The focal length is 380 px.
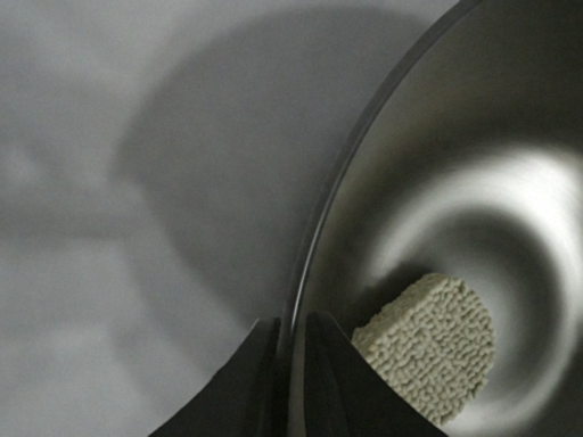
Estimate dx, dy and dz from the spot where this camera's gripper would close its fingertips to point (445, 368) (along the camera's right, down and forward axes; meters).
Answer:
(0.060, 0.027, 0.051)

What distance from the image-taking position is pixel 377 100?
7.1 cm

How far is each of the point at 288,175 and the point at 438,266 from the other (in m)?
0.079

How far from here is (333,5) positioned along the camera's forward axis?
0.569 feet

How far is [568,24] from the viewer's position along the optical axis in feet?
0.378

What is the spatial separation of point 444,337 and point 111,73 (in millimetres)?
172

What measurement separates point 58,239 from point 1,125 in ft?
0.162

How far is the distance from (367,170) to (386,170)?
0.016 meters

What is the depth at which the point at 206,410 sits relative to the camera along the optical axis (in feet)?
0.182

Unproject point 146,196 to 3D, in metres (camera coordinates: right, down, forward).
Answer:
(-0.060, -0.009, 0.158)

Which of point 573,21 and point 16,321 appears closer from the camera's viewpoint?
point 573,21

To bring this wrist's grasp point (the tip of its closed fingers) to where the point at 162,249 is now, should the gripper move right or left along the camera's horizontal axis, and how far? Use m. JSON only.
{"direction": "left", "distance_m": 0.055}

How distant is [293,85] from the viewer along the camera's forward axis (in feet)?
0.557

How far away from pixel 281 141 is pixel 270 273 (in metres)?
0.059

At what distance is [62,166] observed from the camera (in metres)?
0.152

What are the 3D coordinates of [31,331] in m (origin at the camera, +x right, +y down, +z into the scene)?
(-0.103, 0.045, 0.149)

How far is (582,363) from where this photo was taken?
18.2 cm

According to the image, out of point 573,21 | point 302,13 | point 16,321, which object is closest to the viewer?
point 573,21

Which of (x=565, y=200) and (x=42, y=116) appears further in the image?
(x=565, y=200)

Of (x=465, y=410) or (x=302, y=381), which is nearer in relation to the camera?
(x=302, y=381)

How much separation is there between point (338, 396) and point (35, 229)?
0.145 meters

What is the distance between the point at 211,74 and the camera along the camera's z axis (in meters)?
0.163

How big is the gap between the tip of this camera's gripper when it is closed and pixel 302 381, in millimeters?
34

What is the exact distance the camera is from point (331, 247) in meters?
0.146

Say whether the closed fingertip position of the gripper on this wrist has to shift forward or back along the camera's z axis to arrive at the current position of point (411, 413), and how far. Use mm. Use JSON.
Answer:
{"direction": "back", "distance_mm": 45}

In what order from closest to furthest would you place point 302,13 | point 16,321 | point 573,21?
point 573,21 → point 16,321 → point 302,13

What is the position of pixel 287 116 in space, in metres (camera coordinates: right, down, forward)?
(-0.002, -0.045, 0.169)
